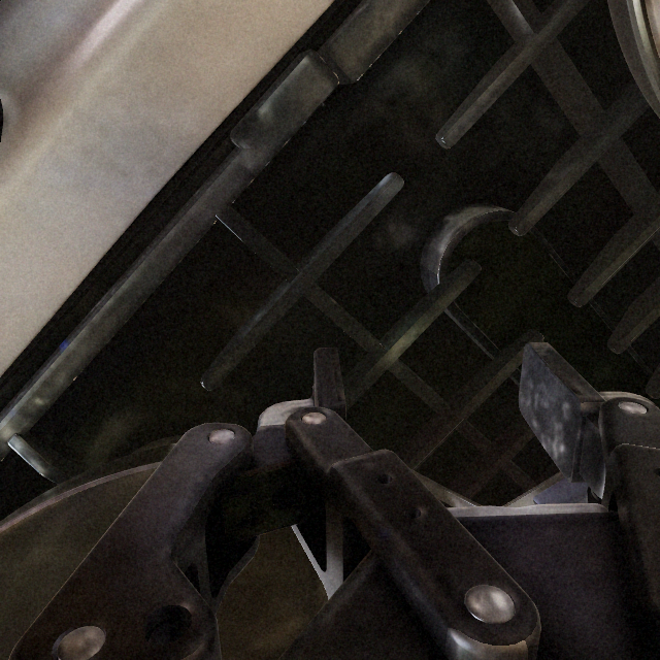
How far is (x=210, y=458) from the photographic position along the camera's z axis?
106mm

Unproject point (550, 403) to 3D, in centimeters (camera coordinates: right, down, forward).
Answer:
(5.5, 1.8, 14.7)

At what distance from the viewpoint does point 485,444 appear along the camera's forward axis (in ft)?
1.079

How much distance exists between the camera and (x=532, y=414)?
159mm

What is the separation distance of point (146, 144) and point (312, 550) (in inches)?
7.29

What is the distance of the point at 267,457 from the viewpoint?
0.117 meters

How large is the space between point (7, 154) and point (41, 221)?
1.09 inches

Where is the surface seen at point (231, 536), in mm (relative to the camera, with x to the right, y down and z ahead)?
(-19, 41, 115)

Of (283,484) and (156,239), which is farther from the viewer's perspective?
(156,239)

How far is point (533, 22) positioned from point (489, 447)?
21.3 centimetres

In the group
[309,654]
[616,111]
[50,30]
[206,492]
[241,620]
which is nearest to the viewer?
[309,654]

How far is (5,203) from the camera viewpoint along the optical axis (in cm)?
23.4

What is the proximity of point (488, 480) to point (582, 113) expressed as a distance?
198mm

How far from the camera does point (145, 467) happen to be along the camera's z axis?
0.200 m

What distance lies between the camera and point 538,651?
7.1 cm

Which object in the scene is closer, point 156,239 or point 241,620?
point 156,239

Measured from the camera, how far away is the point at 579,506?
9.7 cm
